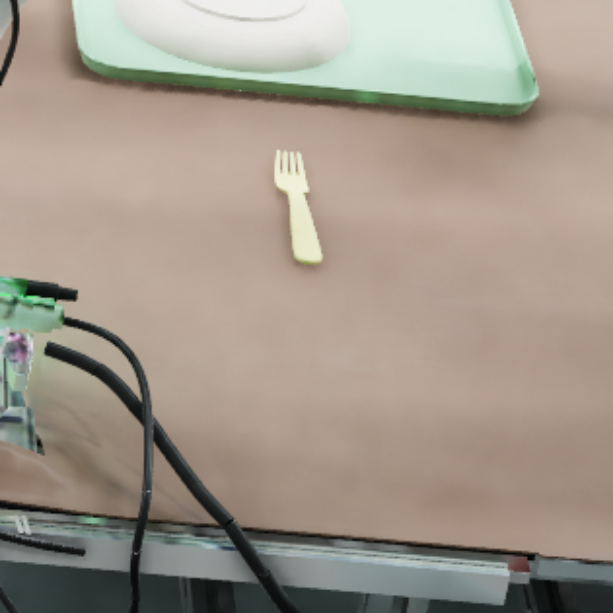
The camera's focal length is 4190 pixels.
For this image, is the white plate at (220, 10) less than 1 metre away from the camera?
A. Yes
B. No
Answer: B
depth from camera for the point at (191, 540)
A. 1.6 metres
B. 5.0 metres
C. 2.8 metres
Answer: C
Find the distance between the yellow fork at (302, 244) and the camera.
A. 3.1 metres
B. 6.7 metres
Answer: A
Depth reading at the point at (353, 117)?
A. 3.4 metres
B. 1.9 metres
Answer: A
Which sits closer to the camera, the point at (144, 549) or the point at (458, 197), in this frame?
A. the point at (144, 549)
B. the point at (458, 197)
Answer: A
Tell me if the point at (123, 493) is beyond 2 metres from the camera.
A. No
B. Yes
Answer: B
Along the viewing direction, how far away is the point at (349, 335)?
A. 1.5 metres
B. 3.1 metres
C. 6.3 metres
Answer: B
How far back from the lens is the point at (71, 405)?
A. 1.6 metres
B. 0.8 metres
C. 2.9 metres
Answer: C
